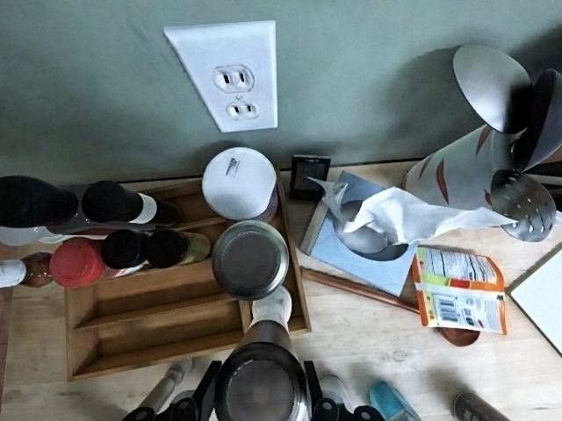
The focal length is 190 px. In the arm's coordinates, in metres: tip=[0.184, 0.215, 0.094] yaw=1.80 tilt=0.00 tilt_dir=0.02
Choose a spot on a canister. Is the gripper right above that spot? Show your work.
Canister: at (251, 195)
Going straight down, the gripper lands at: (267, 344)
Offset right in the picture ~ -0.020 m
Offset up in the picture ~ 0.151 m
Picture right, in the arm's axes = (cos(yaw), sin(yaw)) = (cos(1.80), sin(1.80)) = (-0.227, 0.974)
Picture up, in the arm's axes = (-sin(yaw), cos(yaw)) = (-0.974, -0.227)
Move = offset right * picture right + offset up * picture up = -0.020 * (-0.227, 0.974) + 0.151 * (-0.974, -0.227) = (-0.143, -0.054) m
New position = tip + move = (0.184, 0.215) + (-0.143, -0.054) = (0.041, 0.161) m
Distance to move = sqrt((-0.143)**2 + (-0.054)**2) = 0.153 m
Lined up (within 0.02 m)? 0.153 >= 0.02, so no
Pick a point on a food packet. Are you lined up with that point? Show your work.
Food packet: at (476, 300)
Going straight down, the gripper lands at: (267, 344)
Offset right in the picture ~ 0.322 m
Offset up in the picture ~ 0.005 m
Picture right, in the arm's axes = (cos(yaw), sin(yaw)) = (cos(1.80), sin(1.80)) = (-0.227, 0.974)
Picture up, in the arm's axes = (-sin(yaw), cos(yaw)) = (-0.974, -0.227)
Move = offset right * picture right + offset up * picture up = 0.322 * (-0.227, 0.974) + 0.005 * (-0.974, -0.227) = (-0.078, 0.312) m
New position = tip + move = (0.184, 0.215) + (-0.078, 0.312) = (0.106, 0.527) m
Distance to move = sqrt((-0.078)**2 + 0.312**2) = 0.322 m
Lined up (within 0.02 m)? 0.322 >= 0.02, so no
